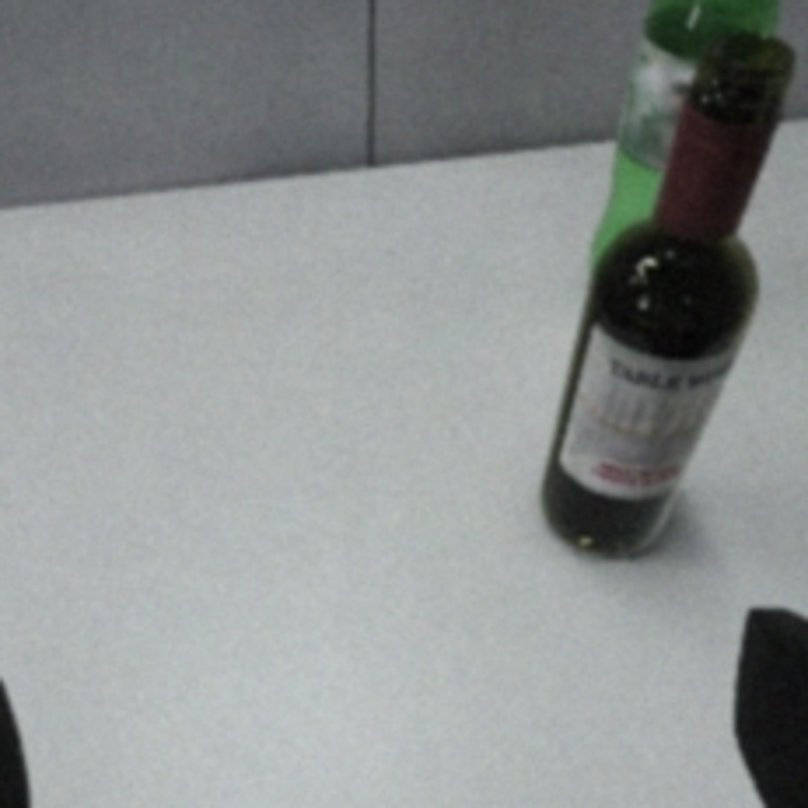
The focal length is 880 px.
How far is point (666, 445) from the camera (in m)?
0.360
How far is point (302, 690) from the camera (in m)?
0.392
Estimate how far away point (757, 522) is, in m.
0.440
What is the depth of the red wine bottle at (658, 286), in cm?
31.5
